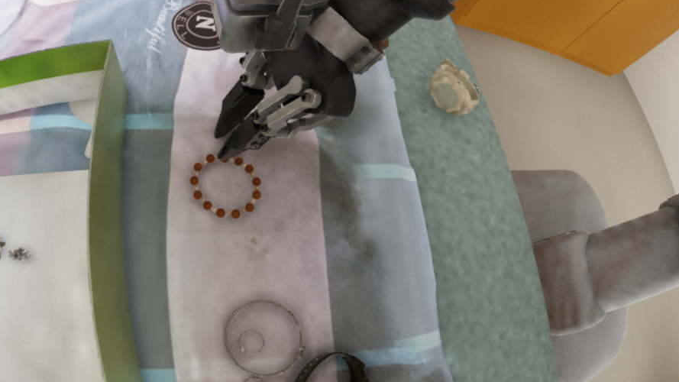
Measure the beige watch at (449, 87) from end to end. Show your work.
True size ≈ 6.1 cm
Opposite edges: (432, 74), (474, 106)
Size in pixels = √((474 − 432)² + (106 − 74)²) = 53 px
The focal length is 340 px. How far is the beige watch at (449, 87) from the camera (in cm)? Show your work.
Depth = focal length × true size / size in pixels = 340 × 6.1 / 53 = 39.1 cm
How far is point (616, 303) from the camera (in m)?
0.532
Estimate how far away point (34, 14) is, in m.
0.218
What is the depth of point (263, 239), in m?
0.264
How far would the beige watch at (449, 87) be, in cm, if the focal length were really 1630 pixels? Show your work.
Depth = focal length × true size / size in pixels = 1630 × 6.1 / 53 = 187.6 cm
